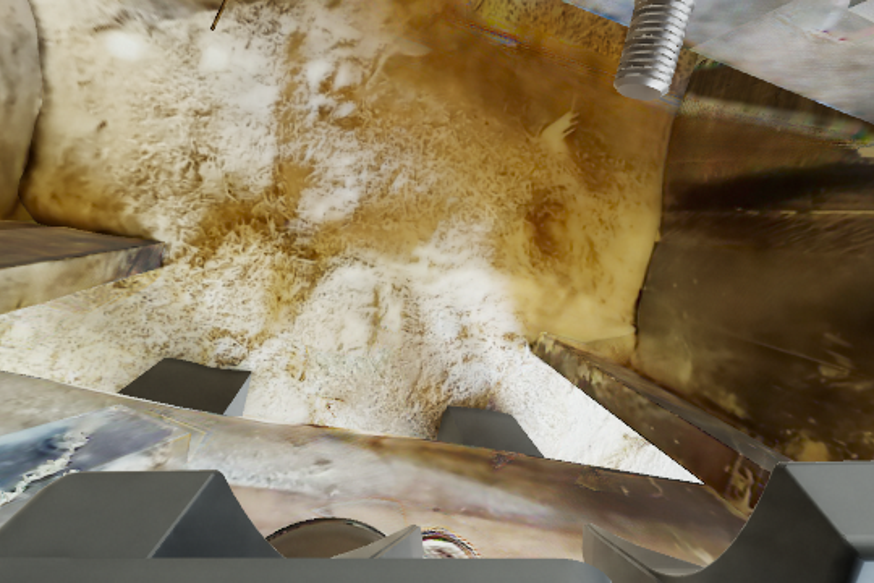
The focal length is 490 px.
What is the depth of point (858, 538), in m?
0.040
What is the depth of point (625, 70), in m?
0.205
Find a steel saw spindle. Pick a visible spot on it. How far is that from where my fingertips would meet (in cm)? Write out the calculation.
Where the fingertips would meet: at (501, 536), depth ≈ 15.0 cm
Steel saw spindle: at (643, 44), depth ≈ 20.0 cm
Forward = object depth − fingertip depth = 20.0 − 15.0 = 5.0 cm
Right of the fingertips ≈ 6.3 cm
Down from the fingertips ≈ -17.7 cm
Total distance = √(forward² + right² + down²) = √(5.0² + 6.3² + (-17.7)²) = 19.4 cm
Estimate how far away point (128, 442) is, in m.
0.246
